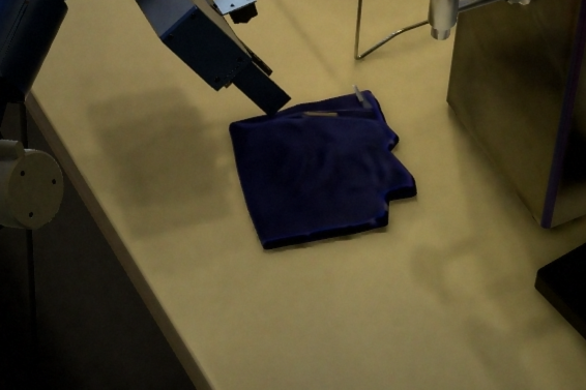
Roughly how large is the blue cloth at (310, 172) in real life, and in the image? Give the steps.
True size ≈ 15.5 cm
Edges: (243, 194), (394, 147)
Apparent size = √((394 − 243)² + (194 − 147)²) = 158 px
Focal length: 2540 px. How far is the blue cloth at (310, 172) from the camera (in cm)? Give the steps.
Distance = focal length × true size / apparent size = 2540 × 15.5 / 158 = 249.2 cm
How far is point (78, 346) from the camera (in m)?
2.742
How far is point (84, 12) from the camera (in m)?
2.508
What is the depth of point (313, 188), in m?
2.351
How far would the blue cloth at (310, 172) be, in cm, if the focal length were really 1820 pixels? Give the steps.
Distance = focal length × true size / apparent size = 1820 × 15.5 / 158 = 178.5 cm
